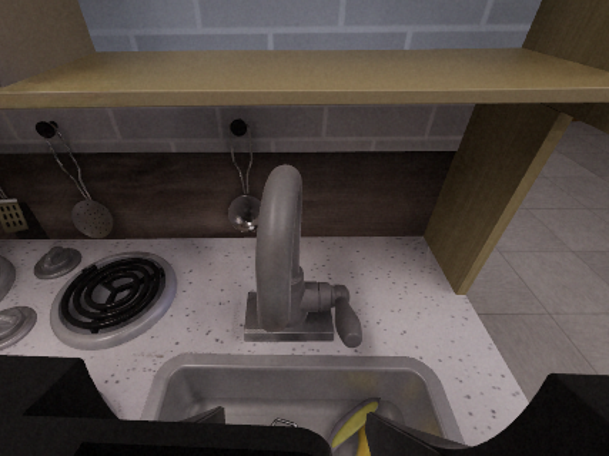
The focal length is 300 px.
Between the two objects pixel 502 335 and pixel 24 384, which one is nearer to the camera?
pixel 24 384

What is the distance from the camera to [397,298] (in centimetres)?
35.7

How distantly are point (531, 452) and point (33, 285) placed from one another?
1.539 ft

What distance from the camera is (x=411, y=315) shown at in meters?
0.340

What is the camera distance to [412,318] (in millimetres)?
337

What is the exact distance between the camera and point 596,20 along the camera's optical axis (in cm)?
20.7

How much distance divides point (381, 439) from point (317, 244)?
308 mm

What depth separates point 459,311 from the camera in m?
0.348

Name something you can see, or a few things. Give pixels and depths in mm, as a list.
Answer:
- hanging slotted spatula (9, 230): 362 mm
- stove knob (9, 317): 286 mm
- tap lever (348, 332): 248 mm
- hanging strainer ladle (106, 217): 374 mm
- tap spout (281, 232): 156 mm

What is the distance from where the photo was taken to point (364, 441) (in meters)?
0.291

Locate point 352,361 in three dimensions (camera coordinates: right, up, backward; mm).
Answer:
(45, -128, -292)

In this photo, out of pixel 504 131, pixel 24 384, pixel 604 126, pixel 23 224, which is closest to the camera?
pixel 24 384

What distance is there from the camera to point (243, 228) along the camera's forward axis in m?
0.384

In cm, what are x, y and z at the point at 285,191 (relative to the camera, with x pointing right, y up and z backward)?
(-1.1, 2.0, -16.4)

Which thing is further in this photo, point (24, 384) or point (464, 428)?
point (464, 428)

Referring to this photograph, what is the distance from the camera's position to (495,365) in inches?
11.88

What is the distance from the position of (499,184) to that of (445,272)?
13.4cm

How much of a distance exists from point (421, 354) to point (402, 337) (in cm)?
2.2
